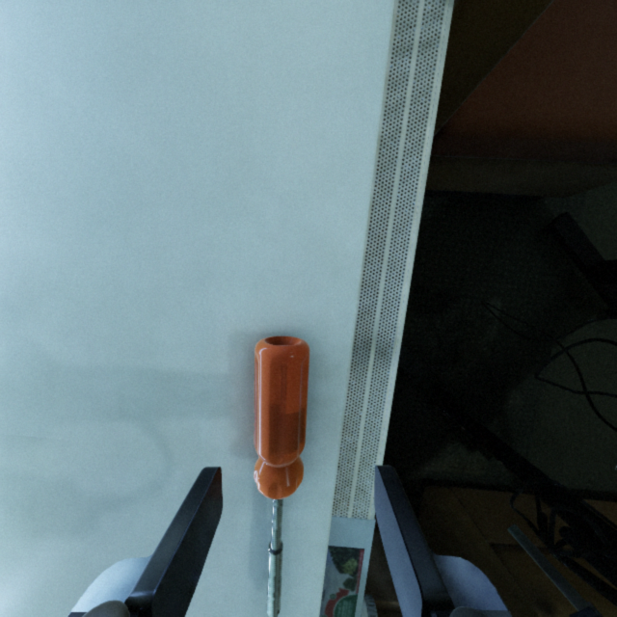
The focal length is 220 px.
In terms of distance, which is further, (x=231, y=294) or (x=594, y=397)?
(x=594, y=397)

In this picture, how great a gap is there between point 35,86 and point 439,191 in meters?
0.98

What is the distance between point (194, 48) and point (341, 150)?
9.7cm

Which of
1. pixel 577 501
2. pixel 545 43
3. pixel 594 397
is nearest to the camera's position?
pixel 545 43

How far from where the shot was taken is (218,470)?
3.24 inches

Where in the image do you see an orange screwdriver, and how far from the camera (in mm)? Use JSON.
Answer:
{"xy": [275, 467], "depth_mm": 118}

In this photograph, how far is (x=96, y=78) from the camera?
0.12m

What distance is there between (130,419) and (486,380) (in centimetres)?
122.4

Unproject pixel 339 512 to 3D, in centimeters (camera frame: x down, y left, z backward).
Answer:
(31.6, -4.9, -33.7)

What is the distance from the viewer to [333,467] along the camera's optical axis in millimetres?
146

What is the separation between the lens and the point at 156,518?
0.491ft

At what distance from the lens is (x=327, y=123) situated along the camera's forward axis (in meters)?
0.12

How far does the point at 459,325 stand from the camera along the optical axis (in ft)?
3.01

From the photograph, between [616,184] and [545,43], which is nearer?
[545,43]

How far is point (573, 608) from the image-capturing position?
58.8cm

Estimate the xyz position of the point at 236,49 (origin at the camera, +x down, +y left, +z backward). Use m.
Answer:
(-0.142, 0.039, -0.119)

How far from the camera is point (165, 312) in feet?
0.44

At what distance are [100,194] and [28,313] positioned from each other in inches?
3.44
